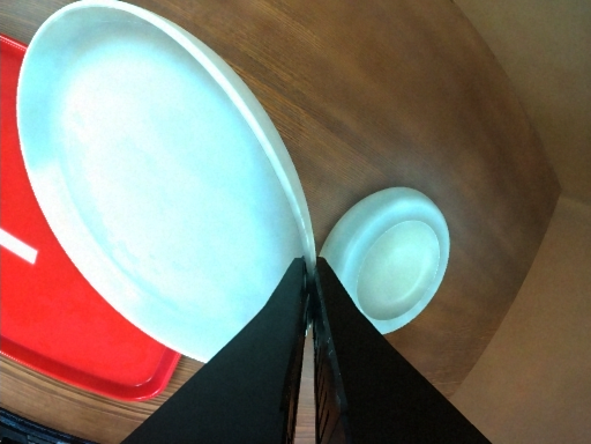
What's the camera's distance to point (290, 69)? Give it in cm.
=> It's 23.9 centimeters away.
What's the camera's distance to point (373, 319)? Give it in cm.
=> It's 32.1 centimeters away.
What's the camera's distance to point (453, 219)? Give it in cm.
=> It's 36.9 centimeters away.
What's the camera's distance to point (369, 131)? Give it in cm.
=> It's 28.4 centimeters away.
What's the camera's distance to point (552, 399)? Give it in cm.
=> It's 38.2 centimeters away.
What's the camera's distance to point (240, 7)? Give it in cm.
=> It's 20.6 centimeters away.
